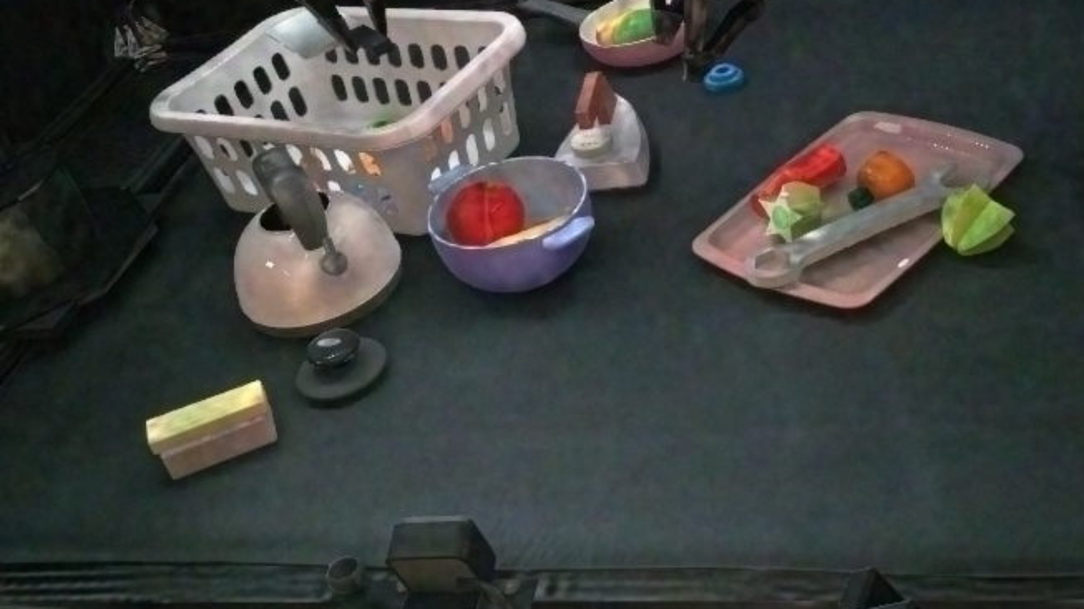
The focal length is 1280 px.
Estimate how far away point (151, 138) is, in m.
1.263
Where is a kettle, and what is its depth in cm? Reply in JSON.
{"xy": [337, 248], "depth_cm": 90.8}
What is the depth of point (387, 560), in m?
0.663
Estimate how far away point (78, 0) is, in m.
1.367
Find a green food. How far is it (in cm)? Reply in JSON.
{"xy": [983, 216], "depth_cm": 83.2}
